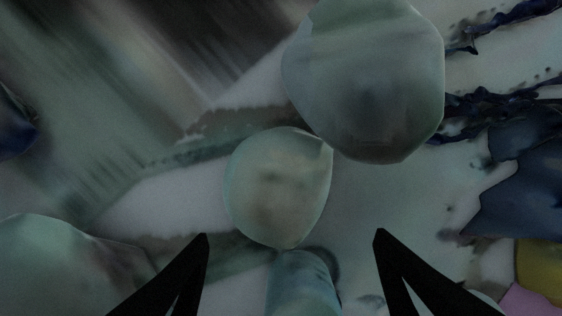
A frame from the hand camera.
In the pointing direction, the distance still to close between the jaws and point (509, 296) is 58 mm.
With the gripper as reference, point (313, 77) sits to the right.
Relative to the end effector, point (509, 296) falls on the right.
The remaining forward travel before the fingers are even with point (506, 309) is 51 mm.
The distance from the camera to point (313, 77) is 143 mm.
